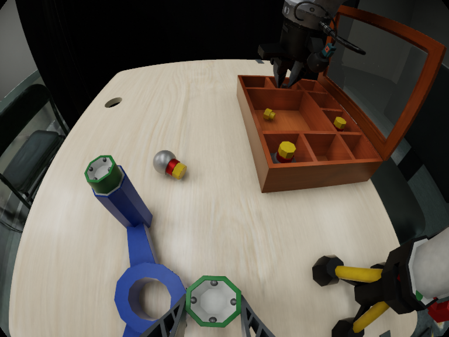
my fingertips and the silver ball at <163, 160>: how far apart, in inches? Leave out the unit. 7
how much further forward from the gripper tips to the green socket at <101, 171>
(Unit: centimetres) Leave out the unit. 7
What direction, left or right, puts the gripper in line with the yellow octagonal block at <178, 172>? left
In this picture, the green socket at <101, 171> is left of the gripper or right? left
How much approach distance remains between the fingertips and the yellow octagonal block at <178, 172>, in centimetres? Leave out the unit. 16
